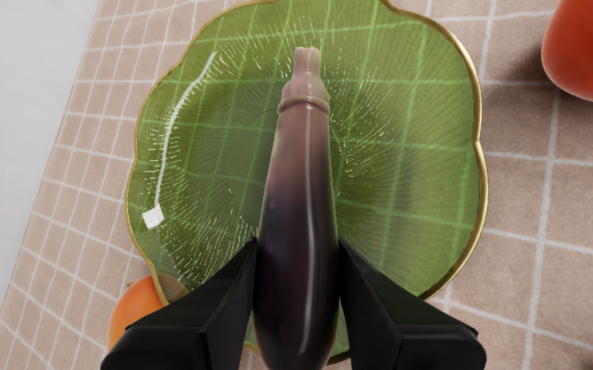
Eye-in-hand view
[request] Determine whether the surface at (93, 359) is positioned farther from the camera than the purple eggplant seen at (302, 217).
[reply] Yep
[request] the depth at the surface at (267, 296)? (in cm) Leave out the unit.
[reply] 9.3
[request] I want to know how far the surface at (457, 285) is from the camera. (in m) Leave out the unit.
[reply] 0.125
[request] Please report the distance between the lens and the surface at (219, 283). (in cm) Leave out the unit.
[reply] 7.4
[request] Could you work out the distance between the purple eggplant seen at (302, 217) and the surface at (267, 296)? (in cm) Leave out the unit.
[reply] 3.9
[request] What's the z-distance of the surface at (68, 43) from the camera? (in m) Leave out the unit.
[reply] 0.298
